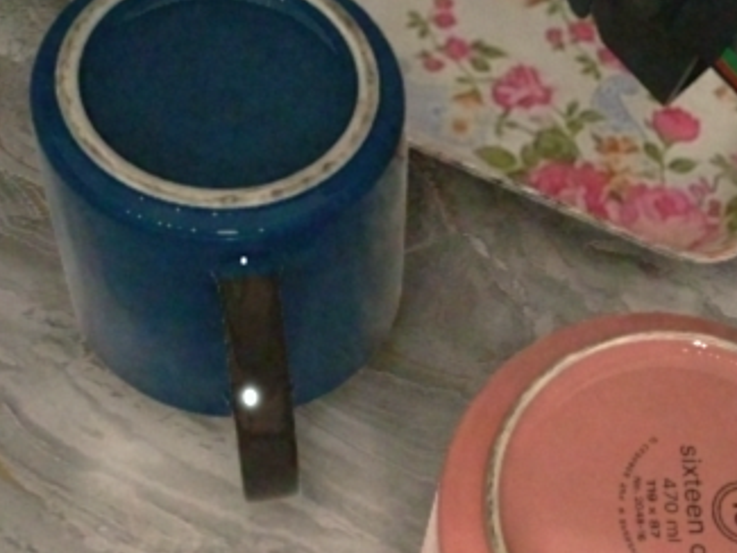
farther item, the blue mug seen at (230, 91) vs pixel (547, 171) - pixel (547, 171)
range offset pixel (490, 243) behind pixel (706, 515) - 0.166 m
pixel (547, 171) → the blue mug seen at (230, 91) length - 0.124 m
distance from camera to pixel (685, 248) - 0.378 m
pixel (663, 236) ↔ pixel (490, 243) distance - 0.052 m
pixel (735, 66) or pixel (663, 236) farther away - pixel (663, 236)
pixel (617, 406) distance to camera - 0.225 m
